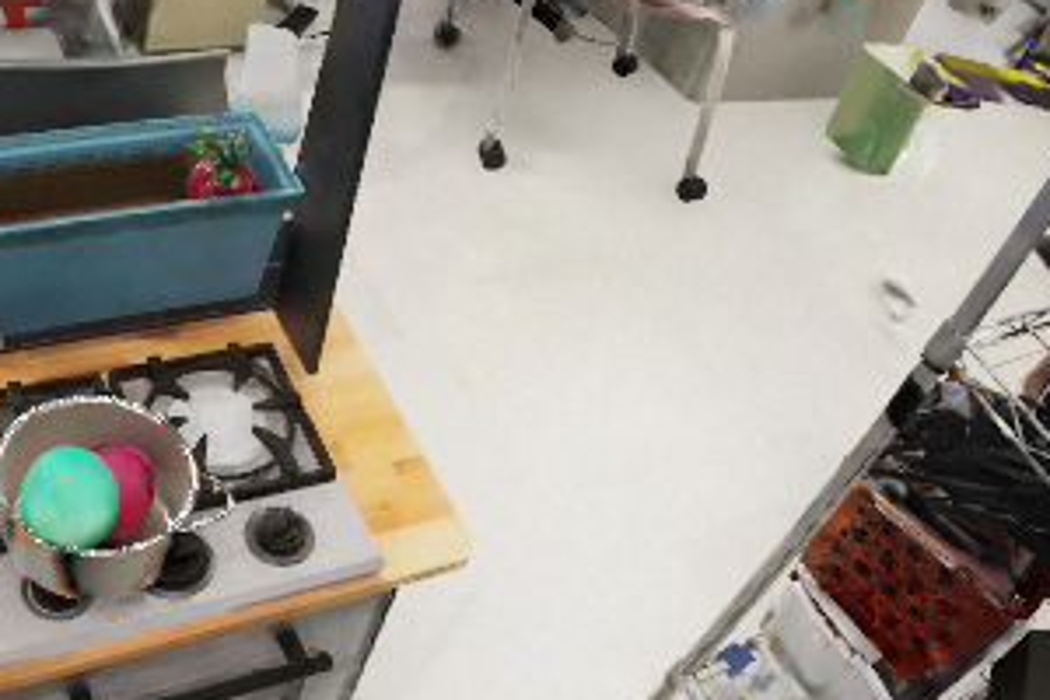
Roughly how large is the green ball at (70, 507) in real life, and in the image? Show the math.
Real size ~ 5.7 cm
Edges: (70, 448), (70, 545)
Size in the image = 545 - 448 = 97 px
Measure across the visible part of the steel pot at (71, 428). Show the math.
Real size ~ 13.5 cm
Edges: (24, 413), (162, 573)
Size in the image = sqrt((162 - 24)**2 + (573 - 413)**2) = 211 px
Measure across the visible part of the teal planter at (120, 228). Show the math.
Real size ~ 14.4 cm
Edges: (104, 126), (135, 314)
Size in the image = sqrt((135 - 104)**2 + (314 - 126)**2) = 191 px
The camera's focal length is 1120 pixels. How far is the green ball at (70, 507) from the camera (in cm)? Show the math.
Distance = focal length * real size / size in the image = 1120 * 5.7 / 97 = 65.8 cm
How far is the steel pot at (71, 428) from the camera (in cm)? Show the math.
Distance = focal length * real size / size in the image = 1120 * 13.5 / 211 = 71.7 cm
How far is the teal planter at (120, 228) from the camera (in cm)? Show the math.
Distance = focal length * real size / size in the image = 1120 * 14.4 / 191 = 84.4 cm
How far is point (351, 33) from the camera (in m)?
0.722
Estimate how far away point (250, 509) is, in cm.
78.3
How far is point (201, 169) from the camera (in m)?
0.787
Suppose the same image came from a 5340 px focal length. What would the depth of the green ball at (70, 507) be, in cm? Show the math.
Distance = focal length * real size / size in the image = 5340 * 5.7 / 97 = 313.8 cm
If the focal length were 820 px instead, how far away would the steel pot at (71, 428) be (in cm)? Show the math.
Distance = focal length * real size / size in the image = 820 * 13.5 / 211 = 52.5 cm
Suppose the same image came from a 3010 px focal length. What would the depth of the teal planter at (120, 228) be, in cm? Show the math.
Distance = focal length * real size / size in the image = 3010 * 14.4 / 191 = 226.9 cm
